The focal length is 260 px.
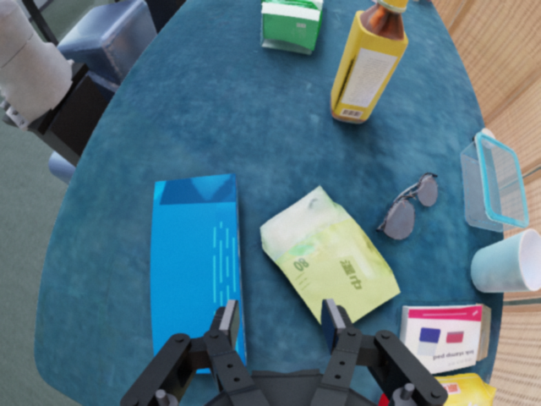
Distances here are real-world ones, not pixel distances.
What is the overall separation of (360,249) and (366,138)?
0.170 metres

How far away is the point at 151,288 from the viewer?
8.86 inches

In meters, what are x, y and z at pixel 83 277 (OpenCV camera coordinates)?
(-0.249, 0.098, 0.268)

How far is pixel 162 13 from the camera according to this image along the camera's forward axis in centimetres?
58.9

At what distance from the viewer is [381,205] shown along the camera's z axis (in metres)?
0.313

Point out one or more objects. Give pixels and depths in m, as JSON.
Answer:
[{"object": "clear food container", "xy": [476, 219], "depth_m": 0.283}, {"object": "eyeglasses", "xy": [399, 216], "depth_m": 0.293}, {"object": "light blue mug", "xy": [520, 266], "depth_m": 0.188}]

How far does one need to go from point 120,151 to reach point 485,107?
1.559 meters

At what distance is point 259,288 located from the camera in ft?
0.906

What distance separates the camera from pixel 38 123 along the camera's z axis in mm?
326

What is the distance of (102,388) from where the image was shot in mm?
221

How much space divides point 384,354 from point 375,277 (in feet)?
0.524

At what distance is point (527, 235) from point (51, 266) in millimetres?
659

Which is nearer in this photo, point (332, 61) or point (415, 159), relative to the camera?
point (415, 159)

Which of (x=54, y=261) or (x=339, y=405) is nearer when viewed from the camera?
(x=339, y=405)

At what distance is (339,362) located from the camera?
9.6 centimetres

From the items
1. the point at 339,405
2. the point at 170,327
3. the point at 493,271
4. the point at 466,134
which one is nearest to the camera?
the point at 339,405

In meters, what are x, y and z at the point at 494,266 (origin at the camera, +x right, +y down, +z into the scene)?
(0.287, 0.082, 0.234)

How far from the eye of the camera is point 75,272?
0.269 m
